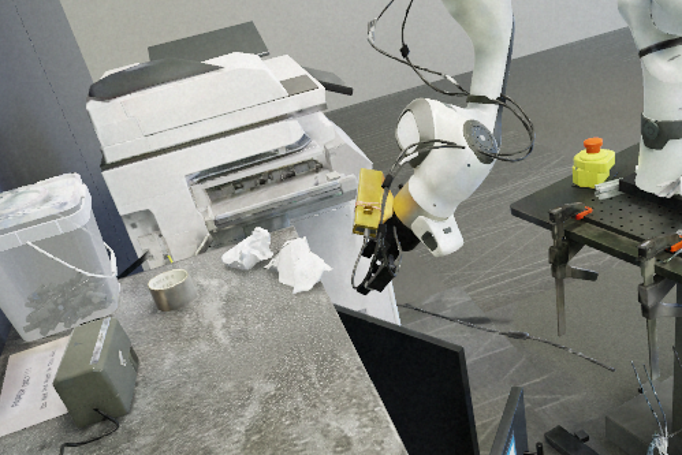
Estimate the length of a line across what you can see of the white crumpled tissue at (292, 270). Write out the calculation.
Actual size ≈ 8.7 cm
Edge pixels: (280, 281), (312, 253)
Size in the image = √((312 - 280)² + (281 - 253)²) = 43 px
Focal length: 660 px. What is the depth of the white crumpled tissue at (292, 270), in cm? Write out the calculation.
Depth = focal length × actual size / size in the image = 660 × 8.7 / 43 = 133.5 cm
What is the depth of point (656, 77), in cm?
118.5
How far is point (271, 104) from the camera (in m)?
1.702
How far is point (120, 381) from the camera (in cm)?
104.4
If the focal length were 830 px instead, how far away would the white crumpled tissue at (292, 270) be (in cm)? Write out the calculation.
Depth = focal length × actual size / size in the image = 830 × 8.7 / 43 = 167.9 cm
